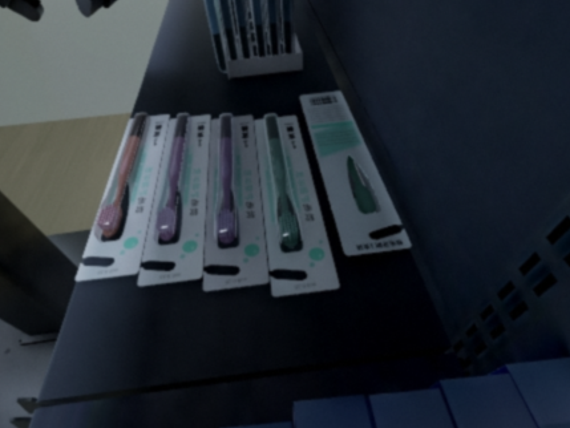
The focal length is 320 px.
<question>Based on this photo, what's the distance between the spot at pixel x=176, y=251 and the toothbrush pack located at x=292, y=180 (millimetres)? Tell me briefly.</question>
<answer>Around 131mm, point to point.</answer>
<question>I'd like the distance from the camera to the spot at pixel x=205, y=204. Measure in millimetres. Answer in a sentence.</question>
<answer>I'd estimate 310mm.</answer>
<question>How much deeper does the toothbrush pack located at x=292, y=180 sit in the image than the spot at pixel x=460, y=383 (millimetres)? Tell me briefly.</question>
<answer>193mm behind.</answer>
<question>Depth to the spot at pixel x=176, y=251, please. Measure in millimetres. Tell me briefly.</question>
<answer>275mm from the camera.</answer>
